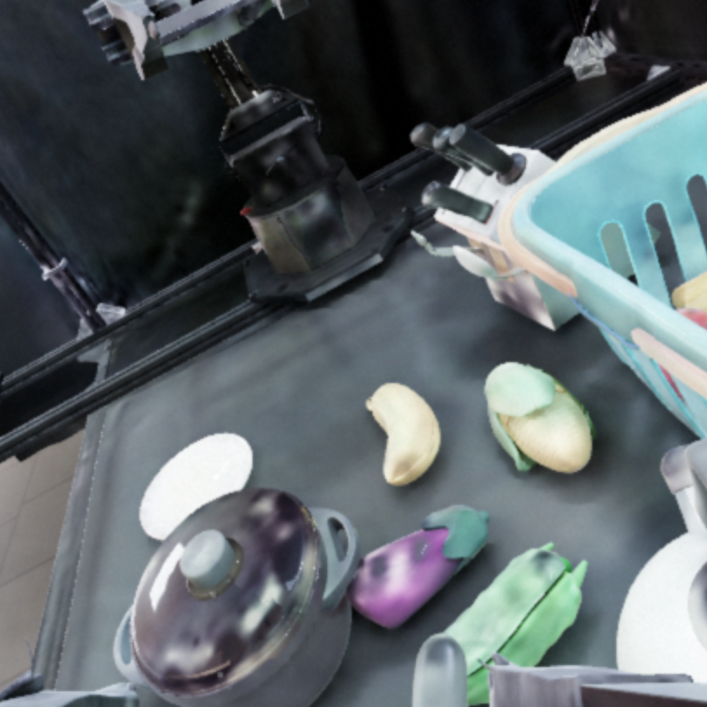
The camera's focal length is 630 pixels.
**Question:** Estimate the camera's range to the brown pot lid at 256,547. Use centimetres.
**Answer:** 34.4

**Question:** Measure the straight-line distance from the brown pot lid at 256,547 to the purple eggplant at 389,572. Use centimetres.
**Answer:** 7.0

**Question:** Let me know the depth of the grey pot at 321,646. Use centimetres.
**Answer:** 33.2

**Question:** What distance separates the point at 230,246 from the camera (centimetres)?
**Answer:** 86.6

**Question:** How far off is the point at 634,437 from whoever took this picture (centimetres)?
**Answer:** 38.3

